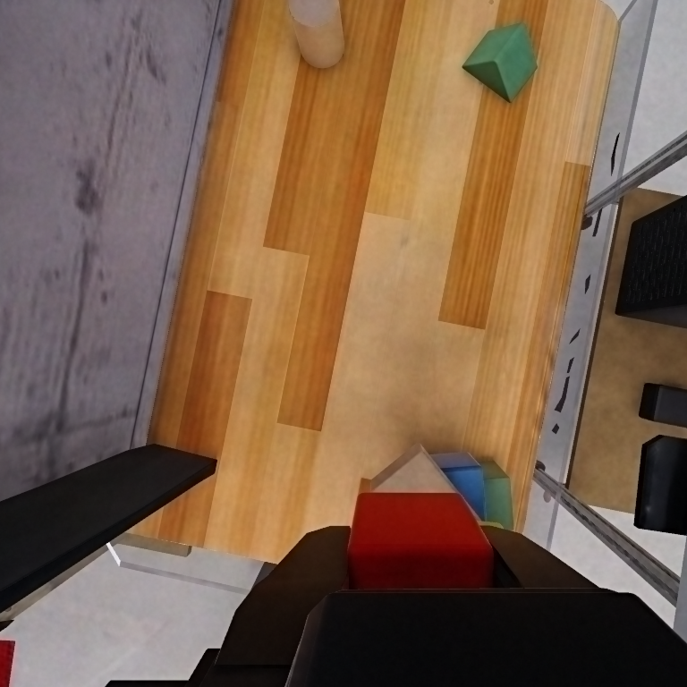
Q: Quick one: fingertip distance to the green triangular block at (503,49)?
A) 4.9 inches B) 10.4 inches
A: B
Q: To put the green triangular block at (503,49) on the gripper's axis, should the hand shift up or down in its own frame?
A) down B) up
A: B
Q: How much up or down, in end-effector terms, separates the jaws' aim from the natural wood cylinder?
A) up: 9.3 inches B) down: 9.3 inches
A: A
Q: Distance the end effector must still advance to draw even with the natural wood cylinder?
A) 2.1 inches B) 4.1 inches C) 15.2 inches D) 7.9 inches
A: B
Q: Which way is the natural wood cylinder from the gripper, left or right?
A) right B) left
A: B
